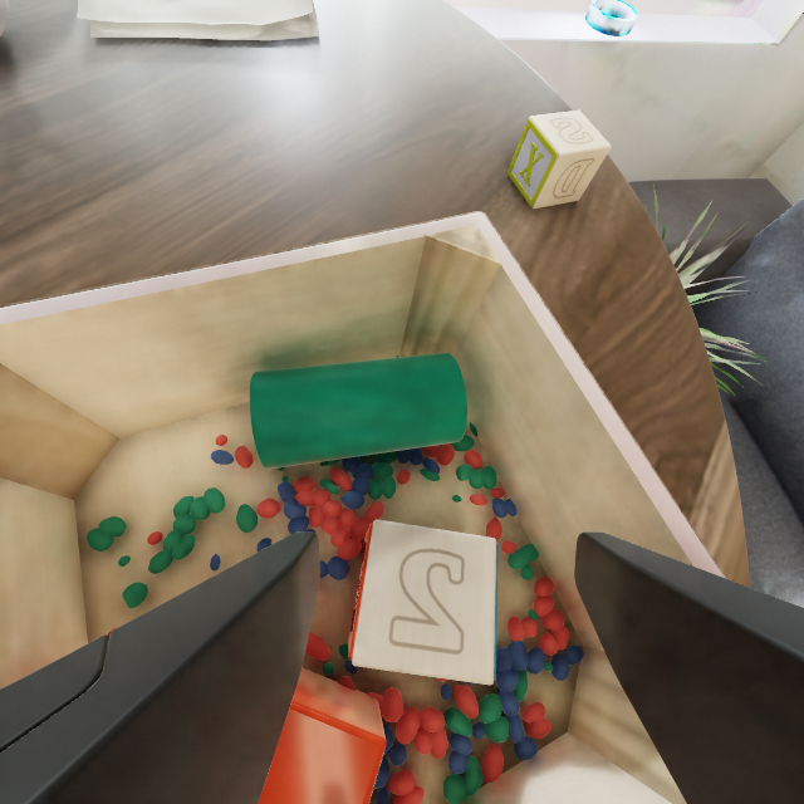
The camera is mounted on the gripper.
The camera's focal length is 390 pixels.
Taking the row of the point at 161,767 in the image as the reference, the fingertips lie above it.
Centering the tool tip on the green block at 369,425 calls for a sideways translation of 17 millimetres left.
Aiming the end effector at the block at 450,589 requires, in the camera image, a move down.
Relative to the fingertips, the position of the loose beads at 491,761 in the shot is lower.
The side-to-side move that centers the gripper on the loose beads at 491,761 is 14 millimetres right.
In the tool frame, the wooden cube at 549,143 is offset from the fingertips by 58 millimetres right, 128 millimetres up and 123 millimetres forward.
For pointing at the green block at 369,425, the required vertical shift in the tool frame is up.
